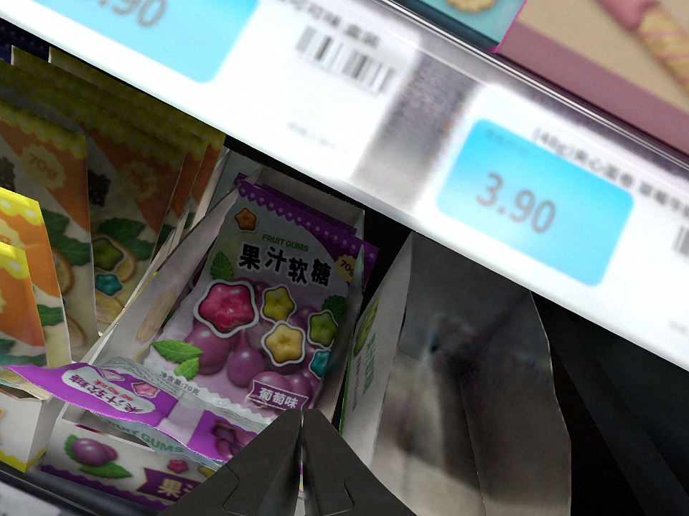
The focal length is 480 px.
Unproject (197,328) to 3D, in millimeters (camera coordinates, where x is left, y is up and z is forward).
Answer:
(81, -39, 261)

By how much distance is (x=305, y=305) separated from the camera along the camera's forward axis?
27.5 centimetres

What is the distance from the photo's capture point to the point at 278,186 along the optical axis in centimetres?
34.2

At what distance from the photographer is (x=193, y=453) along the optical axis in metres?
0.158

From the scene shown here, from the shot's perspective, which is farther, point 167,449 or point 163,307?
point 163,307

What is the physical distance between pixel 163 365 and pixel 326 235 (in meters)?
0.122

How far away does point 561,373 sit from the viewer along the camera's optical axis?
1.751ft

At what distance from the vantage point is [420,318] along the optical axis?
15.30 inches

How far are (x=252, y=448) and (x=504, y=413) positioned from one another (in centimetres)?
26.3

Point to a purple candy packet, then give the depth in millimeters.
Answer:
(153, 417), 151 millimeters

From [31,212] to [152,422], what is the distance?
0.240 feet

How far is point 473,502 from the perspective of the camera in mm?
293

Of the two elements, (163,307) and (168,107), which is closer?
(168,107)

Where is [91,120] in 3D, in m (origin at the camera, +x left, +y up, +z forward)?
(0.106, 0.058, 0.197)

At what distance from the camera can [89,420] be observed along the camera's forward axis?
0.222 m

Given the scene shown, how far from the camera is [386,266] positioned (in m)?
0.505

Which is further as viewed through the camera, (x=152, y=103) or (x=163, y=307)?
(x=163, y=307)

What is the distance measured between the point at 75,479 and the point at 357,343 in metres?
0.205
